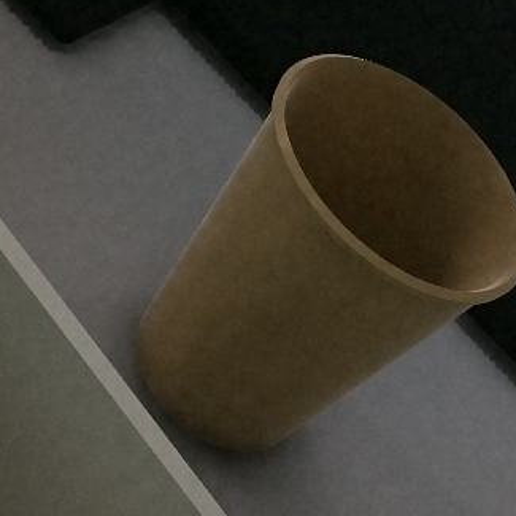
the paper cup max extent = 4.2 inches
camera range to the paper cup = 15.4 inches
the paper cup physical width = 2.5 inches
